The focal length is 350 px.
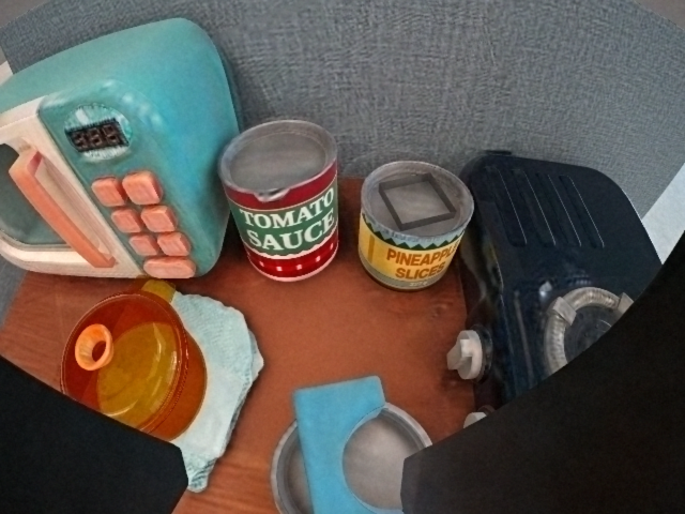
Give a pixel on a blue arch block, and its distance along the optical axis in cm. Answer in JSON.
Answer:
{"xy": [352, 402], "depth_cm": 10.8}

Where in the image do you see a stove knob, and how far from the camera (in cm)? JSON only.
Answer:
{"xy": [467, 352], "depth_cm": 17.2}

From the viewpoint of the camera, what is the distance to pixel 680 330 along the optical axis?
1.0 centimetres

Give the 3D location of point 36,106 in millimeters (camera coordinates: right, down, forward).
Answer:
(-141, -70, 105)

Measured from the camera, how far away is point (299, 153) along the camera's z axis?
0.627 ft

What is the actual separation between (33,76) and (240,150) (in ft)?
0.503

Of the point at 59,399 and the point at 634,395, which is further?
the point at 59,399

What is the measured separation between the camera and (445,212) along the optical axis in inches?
7.91

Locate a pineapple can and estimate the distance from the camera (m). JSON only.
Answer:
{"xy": [401, 267], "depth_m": 0.204}

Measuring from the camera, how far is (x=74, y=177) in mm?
138

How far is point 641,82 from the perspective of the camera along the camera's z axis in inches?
7.14

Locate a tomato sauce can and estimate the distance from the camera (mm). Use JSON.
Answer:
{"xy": [288, 252], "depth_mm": 205}

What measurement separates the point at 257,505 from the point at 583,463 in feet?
0.634

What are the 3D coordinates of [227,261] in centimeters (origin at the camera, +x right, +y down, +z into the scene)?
(-8.4, 0.4, 24.2)

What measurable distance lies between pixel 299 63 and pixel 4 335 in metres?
0.337

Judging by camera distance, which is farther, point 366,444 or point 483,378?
point 483,378

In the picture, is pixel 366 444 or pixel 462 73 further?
pixel 462 73

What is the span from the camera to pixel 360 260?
24.0cm

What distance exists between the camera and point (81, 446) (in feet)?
0.114

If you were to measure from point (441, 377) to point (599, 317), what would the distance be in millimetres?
107

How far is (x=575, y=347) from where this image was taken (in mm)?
158
